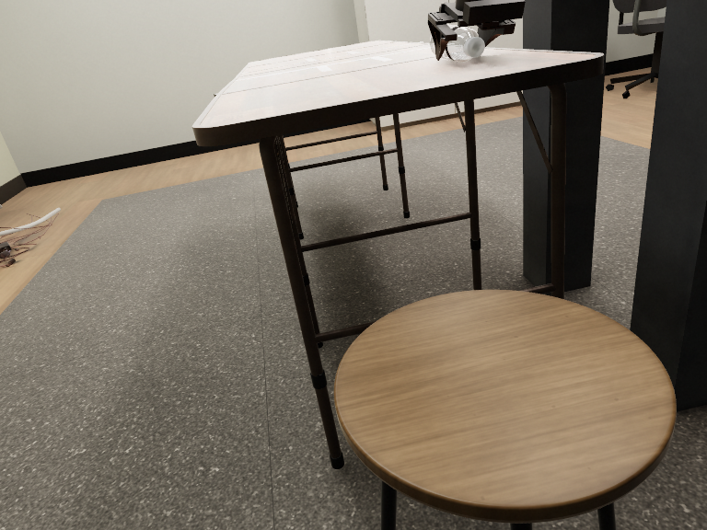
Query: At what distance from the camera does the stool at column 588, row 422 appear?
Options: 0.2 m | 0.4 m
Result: 0.4 m
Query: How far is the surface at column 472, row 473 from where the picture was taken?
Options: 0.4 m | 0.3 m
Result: 0.4 m
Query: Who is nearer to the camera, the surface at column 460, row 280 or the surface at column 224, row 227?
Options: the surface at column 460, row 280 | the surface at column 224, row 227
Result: the surface at column 460, row 280
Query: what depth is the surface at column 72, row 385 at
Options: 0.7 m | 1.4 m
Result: 1.4 m
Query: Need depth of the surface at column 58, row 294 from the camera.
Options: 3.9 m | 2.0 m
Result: 2.0 m
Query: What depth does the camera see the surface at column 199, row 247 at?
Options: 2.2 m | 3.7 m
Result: 2.2 m
